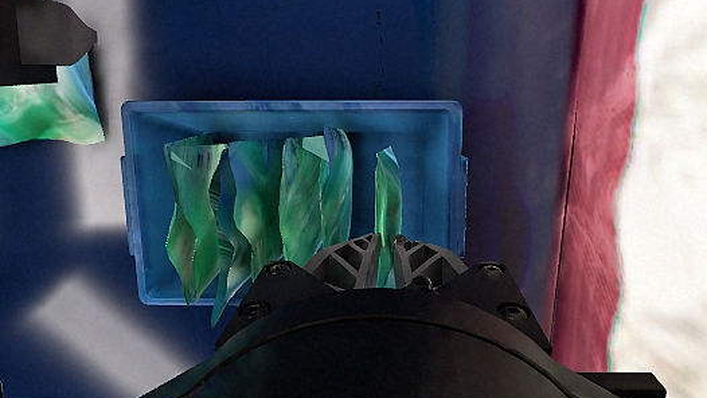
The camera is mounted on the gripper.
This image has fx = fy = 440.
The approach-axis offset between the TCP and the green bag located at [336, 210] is 0.03 m.
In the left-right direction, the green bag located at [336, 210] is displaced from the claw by 0.02 m to the left.
